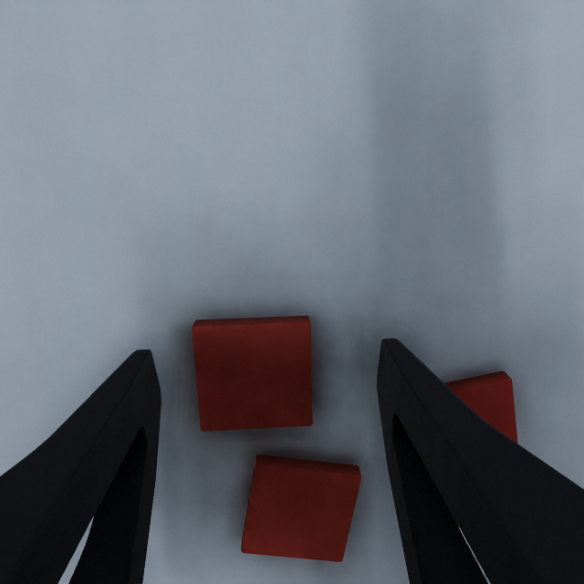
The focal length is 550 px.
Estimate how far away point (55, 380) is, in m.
0.12
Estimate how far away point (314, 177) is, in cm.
11.4
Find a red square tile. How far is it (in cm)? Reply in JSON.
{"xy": [241, 359], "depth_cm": 12.0}
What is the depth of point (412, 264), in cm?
12.1
